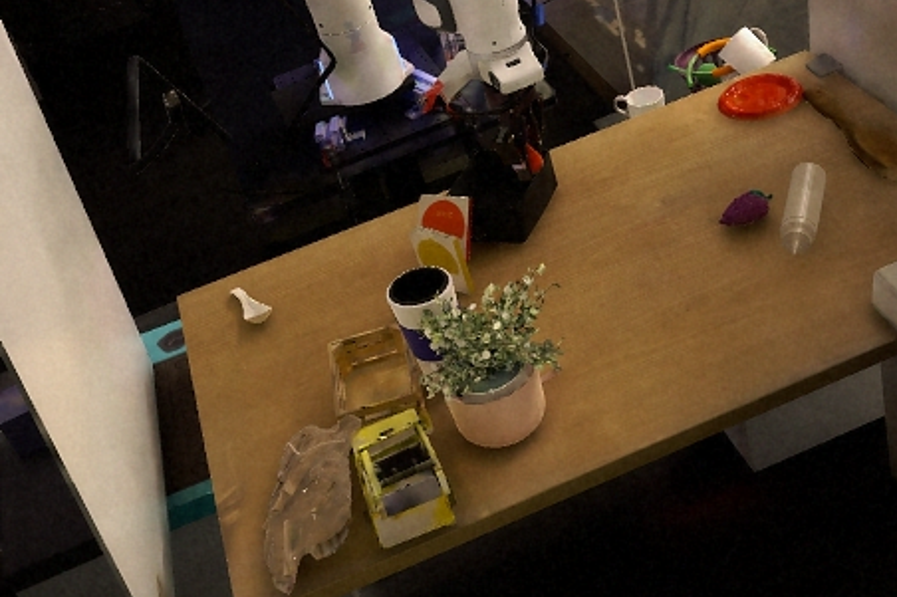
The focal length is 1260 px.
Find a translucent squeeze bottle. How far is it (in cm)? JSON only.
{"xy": [806, 203], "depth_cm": 178.9}
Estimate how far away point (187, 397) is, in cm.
205.9
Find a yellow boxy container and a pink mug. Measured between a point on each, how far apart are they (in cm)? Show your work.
Yellow boxy container: at (415, 492), depth: about 145.5 cm
Pink mug: at (491, 419), depth: about 156.6 cm
Offset in the image plane: about 11.0 cm
Depth offset = 156.6 - 145.5 = 11.1 cm
Total distance = sqrt(offset in the image plane^2 + depth offset^2) = sqrt(11.0^2 + 11.1^2) = 15.6 cm
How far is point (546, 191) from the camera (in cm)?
202.3
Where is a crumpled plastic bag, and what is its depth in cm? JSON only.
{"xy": [324, 496], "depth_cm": 150.9}
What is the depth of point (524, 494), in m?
1.532
